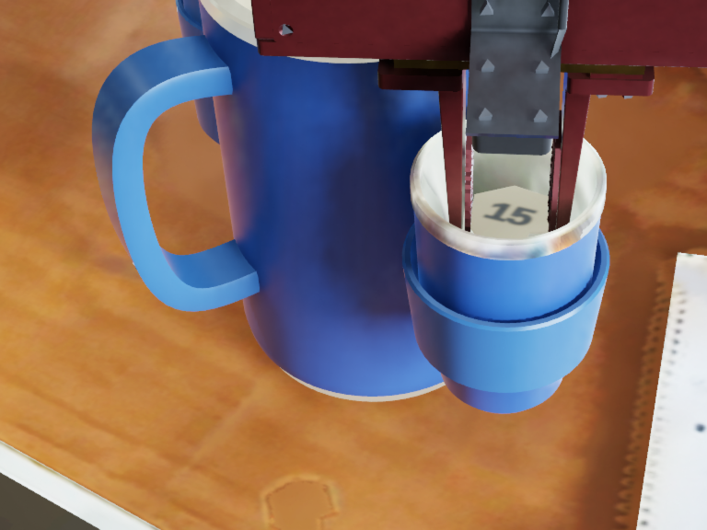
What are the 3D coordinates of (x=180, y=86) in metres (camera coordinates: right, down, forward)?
(-0.065, -0.067, 0.564)

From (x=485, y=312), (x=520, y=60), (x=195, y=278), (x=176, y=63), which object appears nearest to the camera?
(x=520, y=60)

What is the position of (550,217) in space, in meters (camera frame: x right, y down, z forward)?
(0.068, -0.017, 0.526)

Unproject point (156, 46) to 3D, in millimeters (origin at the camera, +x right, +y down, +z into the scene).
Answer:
(-75, -83, 575)

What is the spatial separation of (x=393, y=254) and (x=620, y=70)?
164mm

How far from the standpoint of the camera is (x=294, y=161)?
22.80 inches

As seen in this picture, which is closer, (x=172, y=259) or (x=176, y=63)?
(x=176, y=63)

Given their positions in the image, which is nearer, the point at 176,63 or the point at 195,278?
the point at 176,63

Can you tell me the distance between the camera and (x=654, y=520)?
626mm

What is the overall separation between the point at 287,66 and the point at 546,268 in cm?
12.0

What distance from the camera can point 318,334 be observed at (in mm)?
648

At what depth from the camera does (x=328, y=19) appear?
1.510 feet

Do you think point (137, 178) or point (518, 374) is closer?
point (518, 374)

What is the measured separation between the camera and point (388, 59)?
48.2cm

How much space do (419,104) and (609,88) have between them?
0.331ft

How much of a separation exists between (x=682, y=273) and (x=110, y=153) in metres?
0.29

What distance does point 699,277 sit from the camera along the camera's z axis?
721 mm

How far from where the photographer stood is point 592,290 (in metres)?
0.54

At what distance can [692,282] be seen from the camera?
28.32 inches

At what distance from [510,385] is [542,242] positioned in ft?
0.23

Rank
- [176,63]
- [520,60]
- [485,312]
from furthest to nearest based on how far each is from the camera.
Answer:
1. [176,63]
2. [485,312]
3. [520,60]

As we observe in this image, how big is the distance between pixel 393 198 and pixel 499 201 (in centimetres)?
5.5

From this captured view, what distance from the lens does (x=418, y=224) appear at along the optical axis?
1.737 ft
